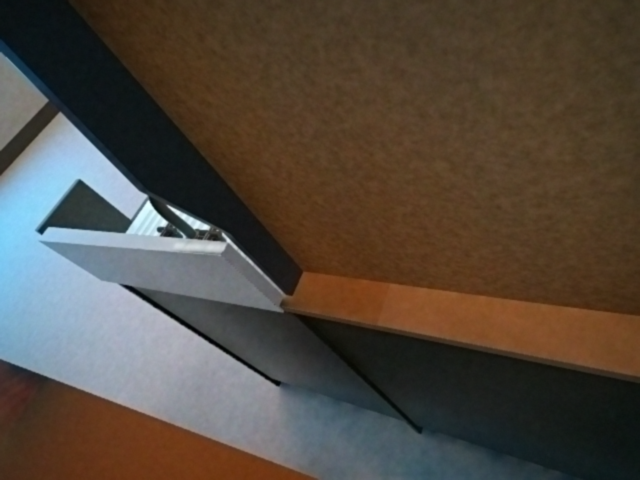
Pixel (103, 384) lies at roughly 125.9 cm from the camera.
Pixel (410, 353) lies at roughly 42.1 cm from the camera.
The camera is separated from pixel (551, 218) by 23.4 cm.
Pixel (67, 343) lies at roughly 145.5 cm from the camera.
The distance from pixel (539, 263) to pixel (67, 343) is 160.1 cm.
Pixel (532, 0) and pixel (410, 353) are 33.9 cm apart.
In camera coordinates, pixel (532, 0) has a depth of 14.6 cm.
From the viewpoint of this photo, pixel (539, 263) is 27.4 cm away.
